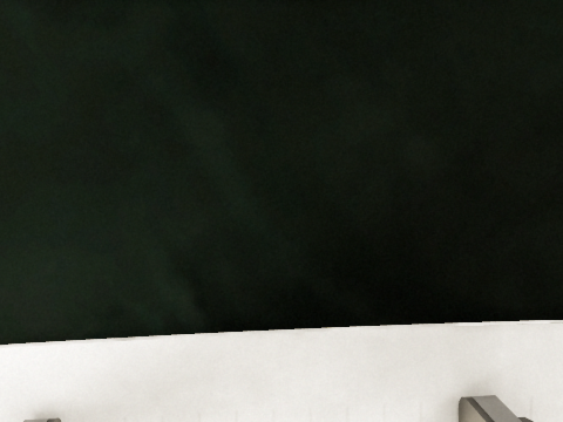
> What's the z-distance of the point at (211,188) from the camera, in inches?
about 5.2 inches
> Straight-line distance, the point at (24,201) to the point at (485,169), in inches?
about 3.7 inches
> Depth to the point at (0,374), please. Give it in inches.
about 5.3 inches
